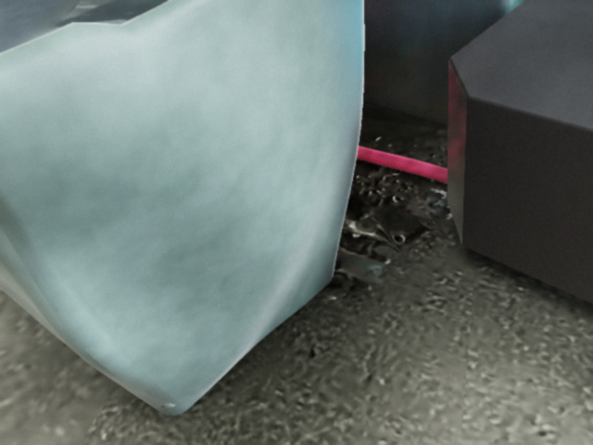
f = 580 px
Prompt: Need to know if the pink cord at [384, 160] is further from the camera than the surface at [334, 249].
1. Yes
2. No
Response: 1. Yes

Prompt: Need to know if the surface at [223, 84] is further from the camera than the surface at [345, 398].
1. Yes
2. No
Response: 2. No

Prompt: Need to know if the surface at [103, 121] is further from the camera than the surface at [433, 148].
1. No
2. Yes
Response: 1. No

